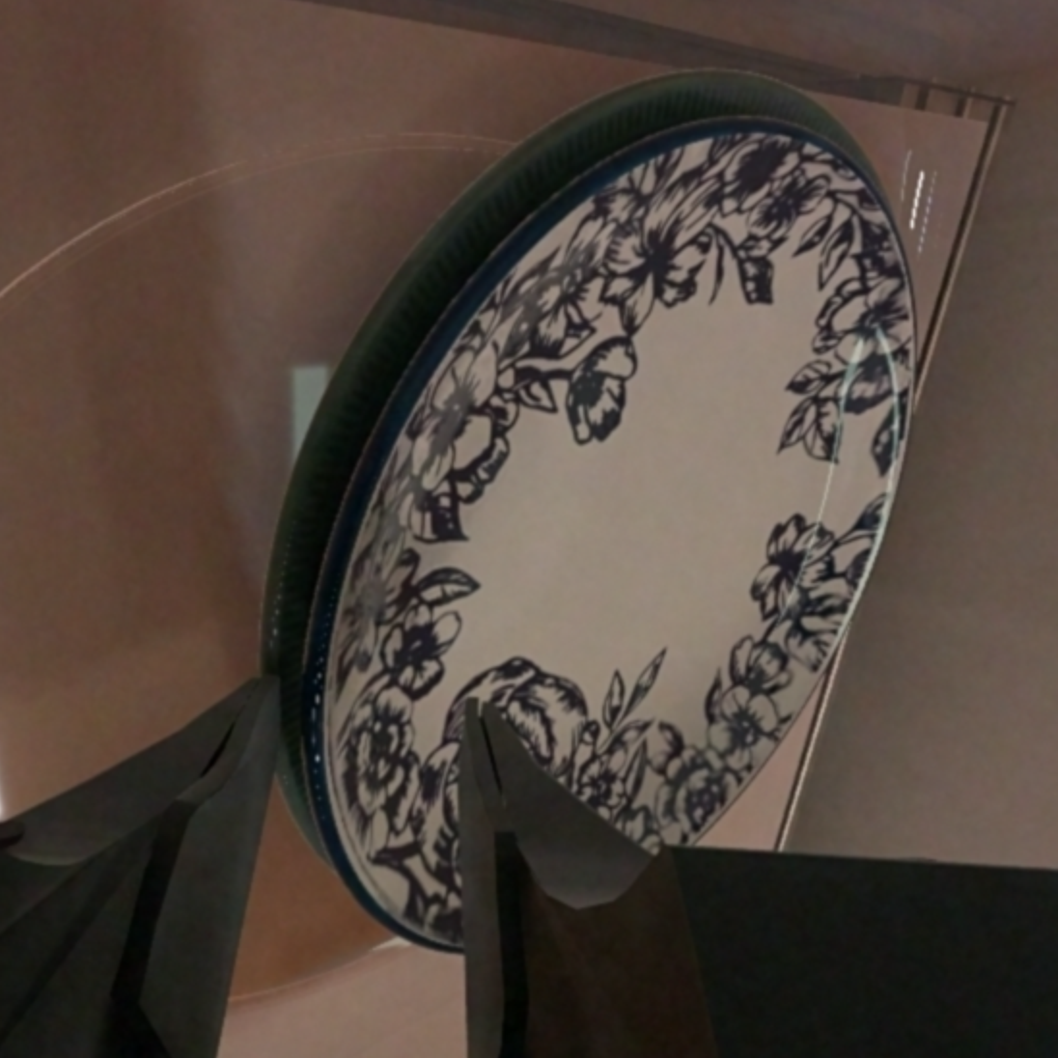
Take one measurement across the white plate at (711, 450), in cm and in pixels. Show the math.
True size ≈ 20.1 cm
Edges: (405, 939), (810, 129)
Size in the image = √((810 − 405)² + (939 − 129)²) = 906 px
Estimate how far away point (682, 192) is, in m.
0.159
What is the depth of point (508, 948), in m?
0.077
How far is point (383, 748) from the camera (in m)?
0.169
